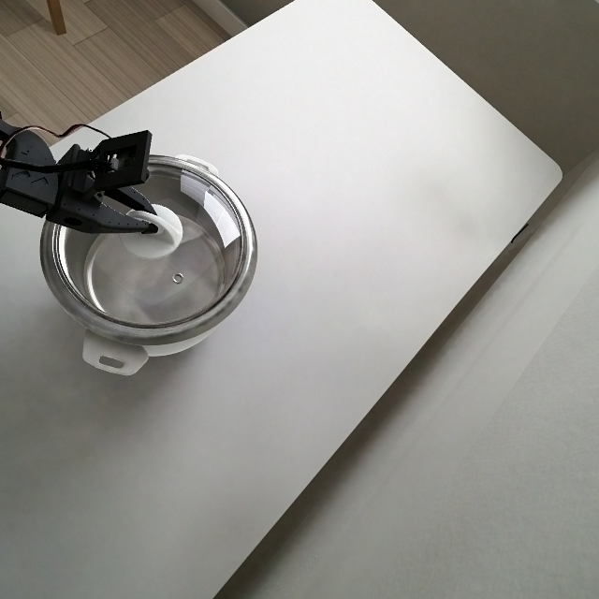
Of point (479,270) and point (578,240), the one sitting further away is point (479,270).
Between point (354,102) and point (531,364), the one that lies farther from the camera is point (354,102).
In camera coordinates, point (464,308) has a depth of 102.0cm.
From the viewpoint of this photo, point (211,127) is 83.1cm away.
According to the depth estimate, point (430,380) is 78.6cm from the camera.
